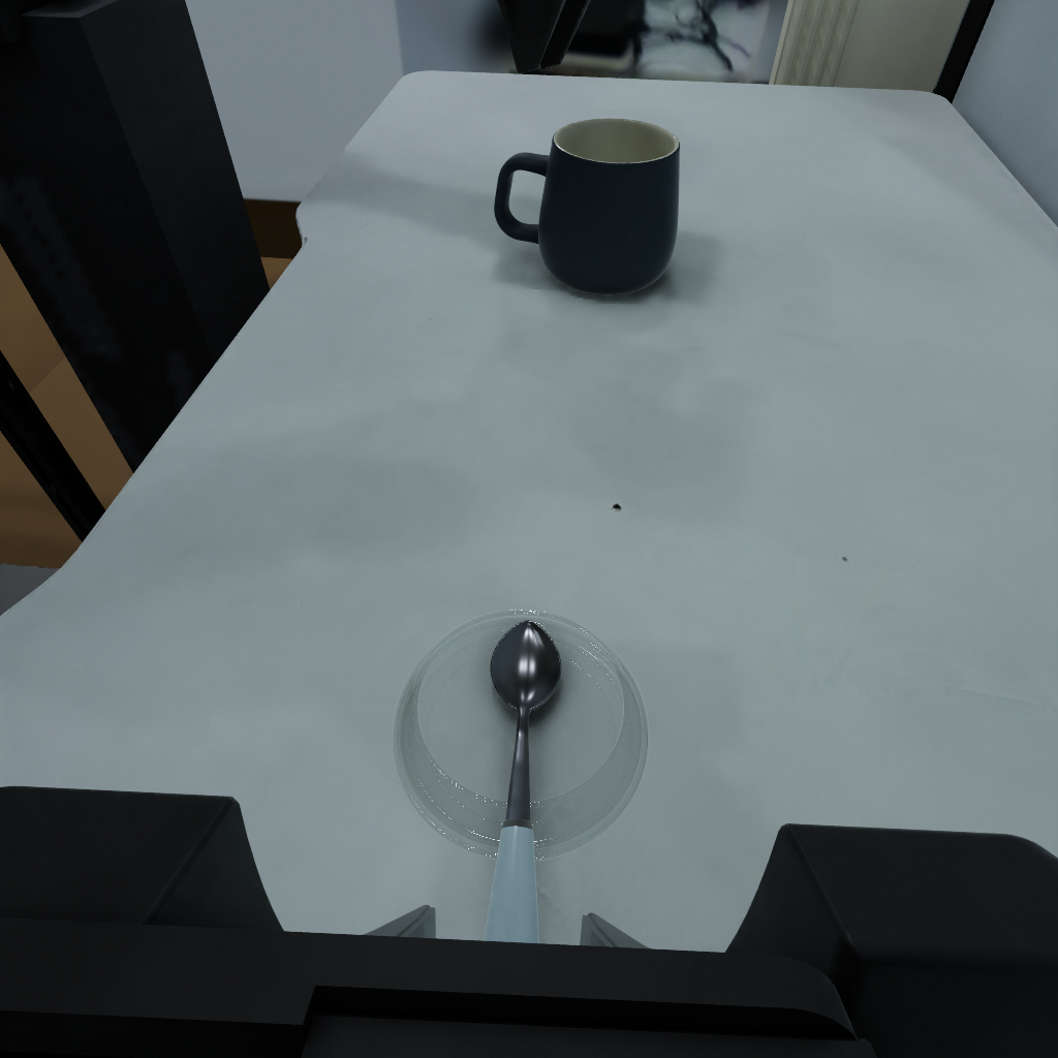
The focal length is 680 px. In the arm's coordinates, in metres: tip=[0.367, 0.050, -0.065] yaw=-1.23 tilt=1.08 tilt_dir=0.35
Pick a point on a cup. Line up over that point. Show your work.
Cup: at (611, 201)
Spot straight below the gripper: (509, 952)
Gap right in the picture: about 0.041 m
Gap up in the picture: about 0.395 m
Picture right, in the arm's axes = (cos(yaw), sin(yaw)) = (cos(-1.23), sin(-1.23)) = (0.334, -0.942)
Picture up, in the arm's axes = (-sin(yaw), cos(yaw)) = (0.942, 0.334)
Move = gap right * picture right + gap up * picture up = 0.041 * (0.334, -0.942) + 0.395 * (0.942, 0.334) = (0.386, 0.093) m
Target = tip + move = (0.367, 0.050) + (0.386, 0.093) = (0.753, 0.143) m
Length of the move = sqrt(0.386^2 + 0.093^2) = 0.397 m
Lined up already (within 0.02 m)? 0.397 >= 0.02, so no
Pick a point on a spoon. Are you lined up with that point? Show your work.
Spoon: at (521, 684)
Spot straight below the gripper: (509, 952)
Gap right in the picture: about -0.002 m
Gap up in the picture: about 0.097 m
Picture right, in the arm's axes = (cos(yaw), sin(yaw)) = (cos(-1.23), sin(-1.23)) = (0.334, -0.942)
Picture up, in the arm's axes = (-sin(yaw), cos(yaw)) = (0.942, 0.334)
Move = gap right * picture right + gap up * picture up = -0.002 * (0.334, -0.942) + 0.097 * (0.942, 0.334) = (0.091, 0.034) m
Target = tip + move = (0.367, 0.050) + (0.091, 0.034) = (0.458, 0.084) m
Length of the move = sqrt(0.091^2 + 0.034^2) = 0.097 m
Lined up (within 0.02 m)? 0.097 >= 0.02, so no
